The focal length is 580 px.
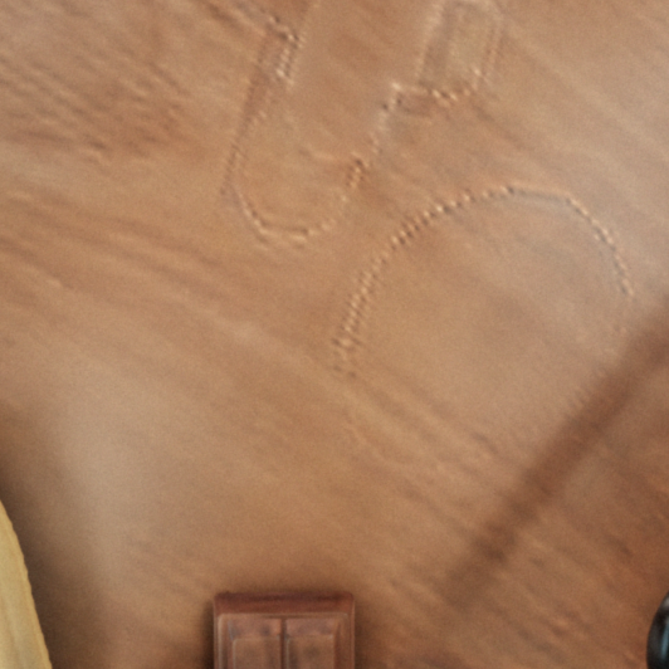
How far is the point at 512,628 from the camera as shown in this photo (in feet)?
0.449

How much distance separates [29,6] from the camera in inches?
4.92

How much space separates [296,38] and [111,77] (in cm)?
4.2

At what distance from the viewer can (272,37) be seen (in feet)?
0.425

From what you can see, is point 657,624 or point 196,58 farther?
point 196,58

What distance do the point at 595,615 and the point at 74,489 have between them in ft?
0.414

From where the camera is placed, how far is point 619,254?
13.7cm

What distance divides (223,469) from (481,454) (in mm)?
60

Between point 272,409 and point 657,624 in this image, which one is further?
point 272,409

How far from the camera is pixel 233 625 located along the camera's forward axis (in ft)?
0.403

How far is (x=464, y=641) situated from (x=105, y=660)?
0.086 m

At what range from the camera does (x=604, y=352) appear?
5.40 inches

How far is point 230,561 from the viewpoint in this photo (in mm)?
131

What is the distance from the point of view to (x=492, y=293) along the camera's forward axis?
135 millimetres

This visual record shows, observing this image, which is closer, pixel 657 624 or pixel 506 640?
pixel 657 624

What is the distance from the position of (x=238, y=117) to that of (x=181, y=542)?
0.098 metres

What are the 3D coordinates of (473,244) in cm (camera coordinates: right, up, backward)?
(3.1, 2.0, -13.4)

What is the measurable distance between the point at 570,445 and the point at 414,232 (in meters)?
0.061

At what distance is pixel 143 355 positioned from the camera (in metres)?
0.129

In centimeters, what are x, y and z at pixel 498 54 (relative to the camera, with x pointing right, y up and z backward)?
(3.6, 6.2, -13.4)

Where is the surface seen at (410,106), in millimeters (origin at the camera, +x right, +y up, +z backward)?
(17, 50, -132)
